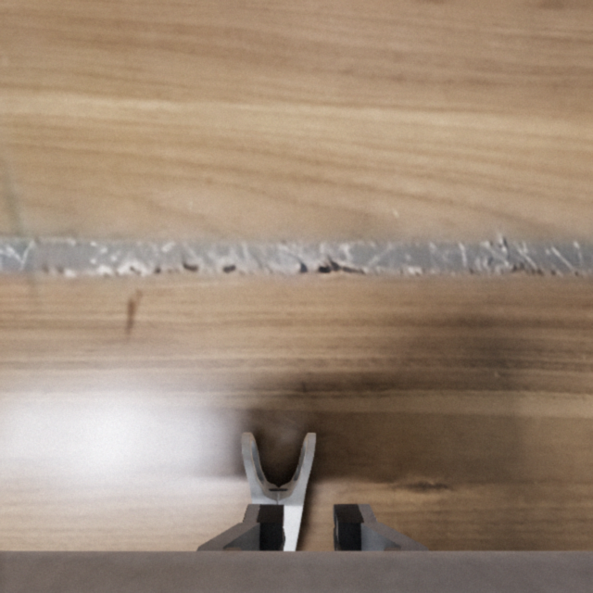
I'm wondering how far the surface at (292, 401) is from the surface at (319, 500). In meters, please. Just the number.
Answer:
0.051
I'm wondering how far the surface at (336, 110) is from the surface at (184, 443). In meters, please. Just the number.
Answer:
0.208
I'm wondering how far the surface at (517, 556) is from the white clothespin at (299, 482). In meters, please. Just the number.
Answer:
0.091
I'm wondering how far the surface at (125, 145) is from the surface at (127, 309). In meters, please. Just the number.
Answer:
0.097
